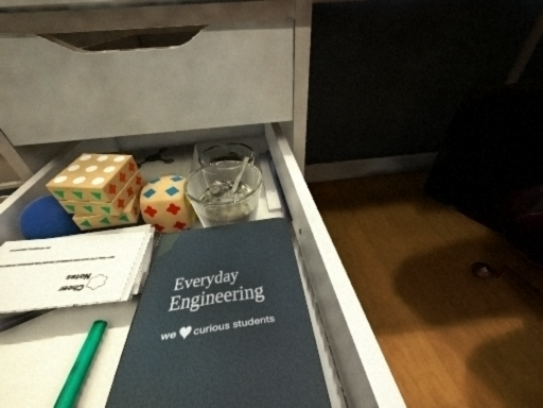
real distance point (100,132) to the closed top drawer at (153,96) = 7.9 cm
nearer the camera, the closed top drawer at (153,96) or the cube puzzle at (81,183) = the cube puzzle
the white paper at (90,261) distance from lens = 21.9 cm
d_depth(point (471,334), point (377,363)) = 53.1 cm
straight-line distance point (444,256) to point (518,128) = 46.2 cm
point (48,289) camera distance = 19.7 cm
